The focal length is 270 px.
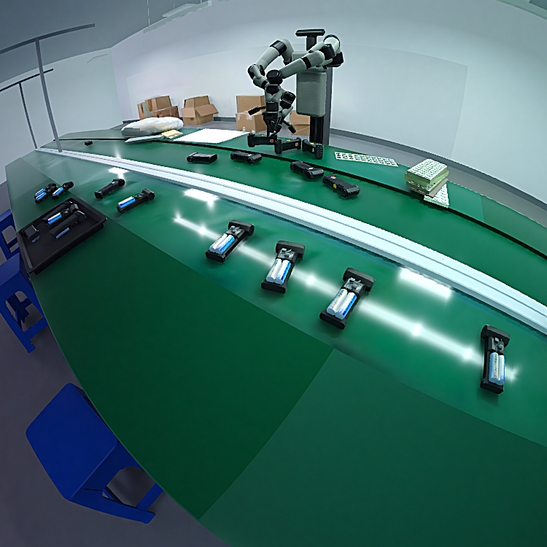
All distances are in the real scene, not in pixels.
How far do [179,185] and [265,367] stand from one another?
895 mm

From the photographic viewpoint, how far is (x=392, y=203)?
2.950 ft

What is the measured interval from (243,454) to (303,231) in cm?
59.6

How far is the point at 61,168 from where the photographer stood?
5.364ft

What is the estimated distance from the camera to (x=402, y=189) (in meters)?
0.96

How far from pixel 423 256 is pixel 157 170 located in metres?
1.22

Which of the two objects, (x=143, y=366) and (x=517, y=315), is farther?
(x=517, y=315)

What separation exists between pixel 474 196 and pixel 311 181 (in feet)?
2.61

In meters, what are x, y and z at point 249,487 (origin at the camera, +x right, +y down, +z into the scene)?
(-0.033, 0.300, 0.289)

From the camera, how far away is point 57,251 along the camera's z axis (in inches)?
25.87

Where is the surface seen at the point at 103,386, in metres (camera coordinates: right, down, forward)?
(-0.312, 0.209, 0.393)

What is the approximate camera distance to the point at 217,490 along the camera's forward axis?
28.4cm

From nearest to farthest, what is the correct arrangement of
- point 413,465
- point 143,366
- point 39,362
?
point 413,465, point 143,366, point 39,362

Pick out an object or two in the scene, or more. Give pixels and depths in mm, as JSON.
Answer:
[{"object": "white sheet", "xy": [221, 136], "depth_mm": 1581}]

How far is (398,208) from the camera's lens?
34.34 inches

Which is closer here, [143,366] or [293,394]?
[293,394]

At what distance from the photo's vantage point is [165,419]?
361 mm

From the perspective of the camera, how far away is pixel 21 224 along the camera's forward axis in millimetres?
908
